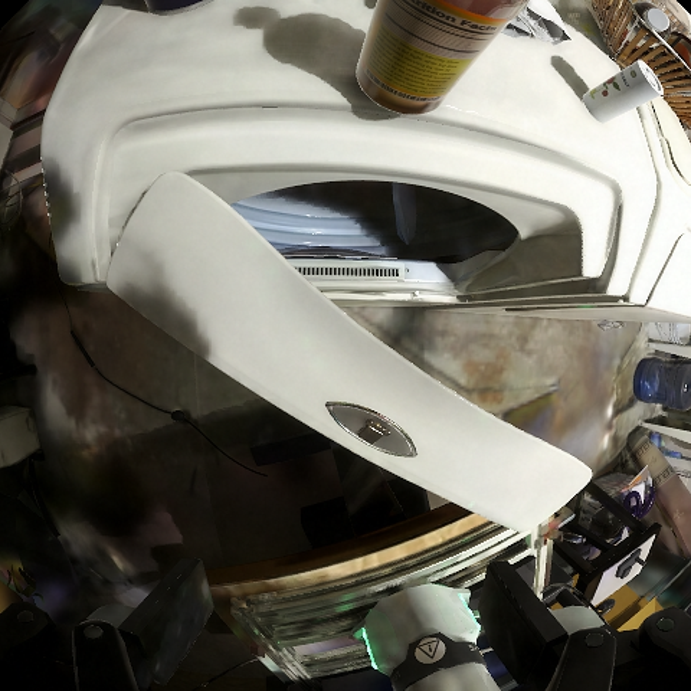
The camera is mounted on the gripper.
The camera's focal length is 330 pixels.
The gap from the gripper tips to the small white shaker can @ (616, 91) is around 0.429 meters.
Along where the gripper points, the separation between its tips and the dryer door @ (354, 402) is 0.165 meters.
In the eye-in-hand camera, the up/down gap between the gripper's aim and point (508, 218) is 0.237 meters up.
